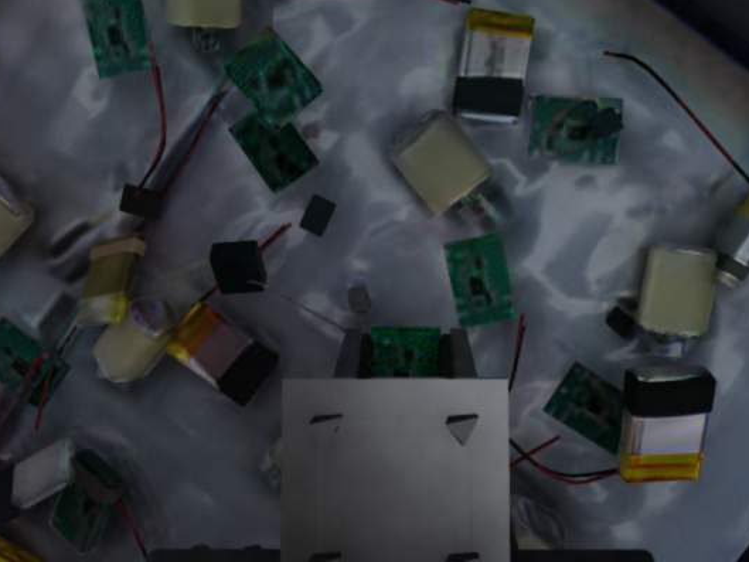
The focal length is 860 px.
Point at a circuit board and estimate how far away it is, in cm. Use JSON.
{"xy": [23, 378], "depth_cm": 27.1}
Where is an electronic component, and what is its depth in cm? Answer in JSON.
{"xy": [661, 411], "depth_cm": 21.0}
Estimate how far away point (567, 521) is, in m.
0.261
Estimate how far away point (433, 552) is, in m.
0.101
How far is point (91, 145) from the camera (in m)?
0.264
